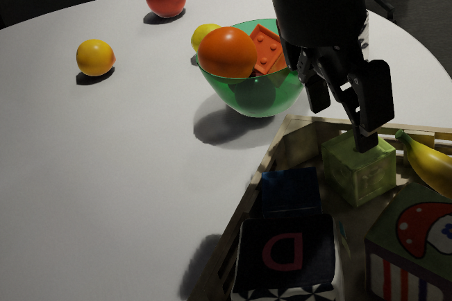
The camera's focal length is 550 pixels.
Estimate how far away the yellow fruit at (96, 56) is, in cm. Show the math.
Actual size ≈ 5.8 cm
Edge pixels: (77, 63), (113, 51)
Apparent size = √((113 − 77)² + (63 − 51)²) = 38 px
Depth = focal length × actual size ÷ apparent size = 550 × 5.8 ÷ 38 = 83.9 cm
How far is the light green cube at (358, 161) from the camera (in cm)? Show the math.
Actual size ≈ 7.4 cm
Edge pixels: (343, 133), (377, 196)
Apparent size = √((377 − 343)² + (196 − 133)²) = 72 px
Depth = focal length × actual size ÷ apparent size = 550 × 7.4 ÷ 72 = 56.5 cm
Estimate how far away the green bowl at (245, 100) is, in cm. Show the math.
Actual size ≈ 11.7 cm
Edge pixels: (206, 80), (298, 97)
Apparent size = √((298 − 206)² + (97 − 80)²) = 94 px
Depth = focal length × actual size ÷ apparent size = 550 × 11.7 ÷ 94 = 68.5 cm
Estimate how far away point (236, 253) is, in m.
0.51
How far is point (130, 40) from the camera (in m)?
0.96
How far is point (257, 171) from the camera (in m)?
0.55
